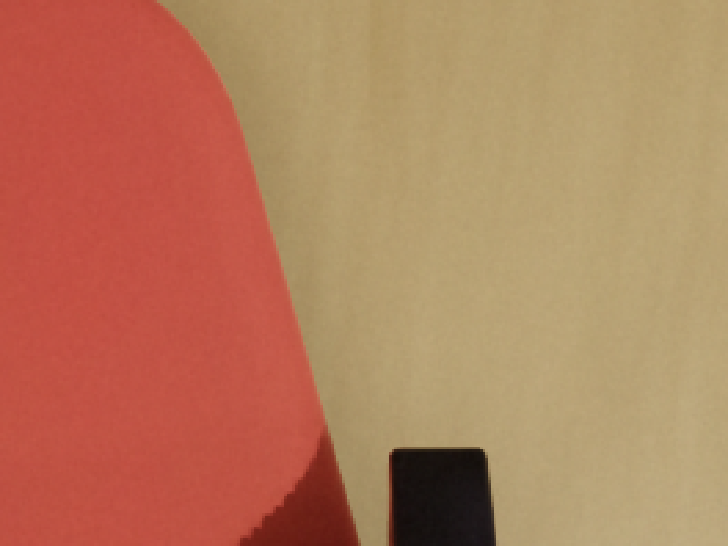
- distance camera to pixel (503, 544): 8.6 in
- Euclidean distance pixel (522, 426) to pixel (354, 282): 0.8 in
- pixel (26, 517) range from camera: 6.9 in
- pixel (522, 426) z distance from camera: 8.7 in
- depth to pixel (290, 268): 8.6 in
- range pixel (290, 268) to pixel (26, 517): 2.0 in
